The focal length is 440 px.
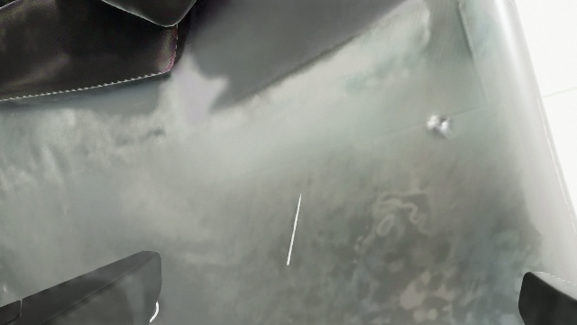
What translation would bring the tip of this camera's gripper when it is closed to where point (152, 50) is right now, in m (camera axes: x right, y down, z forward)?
(-0.081, -0.086, 0.115)

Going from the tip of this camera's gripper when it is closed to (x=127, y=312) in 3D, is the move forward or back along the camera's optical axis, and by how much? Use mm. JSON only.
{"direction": "back", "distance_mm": 18}

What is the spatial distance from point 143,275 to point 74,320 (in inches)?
0.93

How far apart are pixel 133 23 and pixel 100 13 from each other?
19 millimetres

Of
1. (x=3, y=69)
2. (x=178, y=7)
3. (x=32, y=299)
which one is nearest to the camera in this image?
(x=32, y=299)

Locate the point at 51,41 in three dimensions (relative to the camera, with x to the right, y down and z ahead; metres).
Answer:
(-0.123, -0.063, 0.229)

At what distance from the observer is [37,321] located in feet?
0.217

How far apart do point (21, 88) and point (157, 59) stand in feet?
0.258

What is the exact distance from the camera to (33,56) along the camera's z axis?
230 mm

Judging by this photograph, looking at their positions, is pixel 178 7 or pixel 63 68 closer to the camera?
pixel 178 7

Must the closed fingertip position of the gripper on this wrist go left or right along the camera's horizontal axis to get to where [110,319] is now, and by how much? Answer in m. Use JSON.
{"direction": "left", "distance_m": 0.046}

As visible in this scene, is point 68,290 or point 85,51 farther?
point 85,51

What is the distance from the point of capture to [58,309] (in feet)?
0.233

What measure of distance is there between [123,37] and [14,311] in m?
0.181

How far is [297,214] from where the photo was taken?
0.226 m

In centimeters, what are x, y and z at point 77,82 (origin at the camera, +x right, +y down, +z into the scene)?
(-11.2, -4.2, 23.4)

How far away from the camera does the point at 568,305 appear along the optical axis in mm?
86

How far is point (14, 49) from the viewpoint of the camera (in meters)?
0.228

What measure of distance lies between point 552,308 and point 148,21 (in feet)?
0.678

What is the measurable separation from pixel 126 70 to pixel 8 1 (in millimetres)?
71

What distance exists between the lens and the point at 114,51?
0.744 feet

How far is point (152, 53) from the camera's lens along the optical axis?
0.223 metres

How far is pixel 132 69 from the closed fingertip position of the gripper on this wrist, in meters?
0.171

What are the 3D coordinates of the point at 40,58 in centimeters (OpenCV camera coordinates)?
(-13.0, -5.5, 23.0)

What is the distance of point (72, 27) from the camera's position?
0.746ft

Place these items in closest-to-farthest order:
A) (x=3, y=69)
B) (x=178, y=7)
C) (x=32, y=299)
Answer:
(x=32, y=299) < (x=178, y=7) < (x=3, y=69)

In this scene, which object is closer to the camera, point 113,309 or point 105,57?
point 113,309
